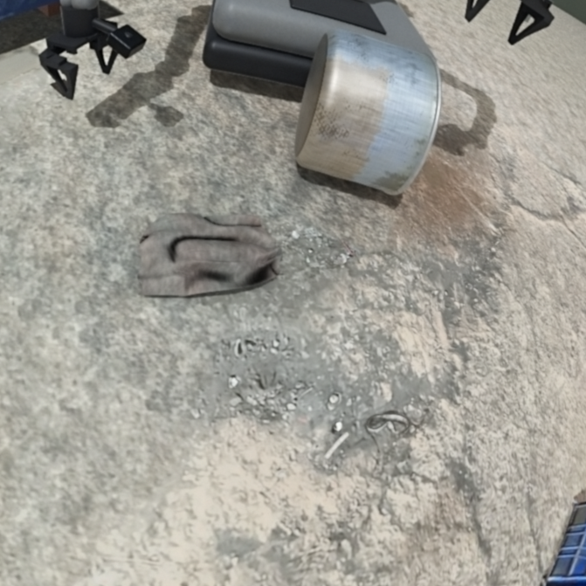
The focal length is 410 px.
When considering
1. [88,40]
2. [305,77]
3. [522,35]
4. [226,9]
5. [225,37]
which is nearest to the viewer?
[88,40]

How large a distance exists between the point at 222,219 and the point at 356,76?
0.925 ft

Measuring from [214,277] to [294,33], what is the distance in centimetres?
46.5

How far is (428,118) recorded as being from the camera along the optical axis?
523mm

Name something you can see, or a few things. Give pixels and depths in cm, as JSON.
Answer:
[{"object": "grey brown rag", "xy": [174, 250], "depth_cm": 51.6}, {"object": "metal cylinder", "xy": [393, 100], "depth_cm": 51.1}]

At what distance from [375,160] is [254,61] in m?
0.315

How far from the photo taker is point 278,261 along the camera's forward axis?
0.569 m

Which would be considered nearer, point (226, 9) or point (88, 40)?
point (88, 40)

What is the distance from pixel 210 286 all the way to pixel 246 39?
46.7cm

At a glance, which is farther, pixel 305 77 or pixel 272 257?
pixel 305 77

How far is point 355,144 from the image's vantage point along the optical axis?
549mm

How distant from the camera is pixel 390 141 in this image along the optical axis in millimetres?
542

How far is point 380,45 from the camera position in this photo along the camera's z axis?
1.709 feet

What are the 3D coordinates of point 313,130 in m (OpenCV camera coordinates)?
(0.035, -0.224, 0.540)

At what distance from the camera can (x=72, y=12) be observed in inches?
15.44

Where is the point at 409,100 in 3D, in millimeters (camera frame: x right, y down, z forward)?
(174, -257, 514)

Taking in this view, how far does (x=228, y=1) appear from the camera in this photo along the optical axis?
57.4 centimetres

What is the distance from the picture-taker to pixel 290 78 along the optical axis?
27.71 inches
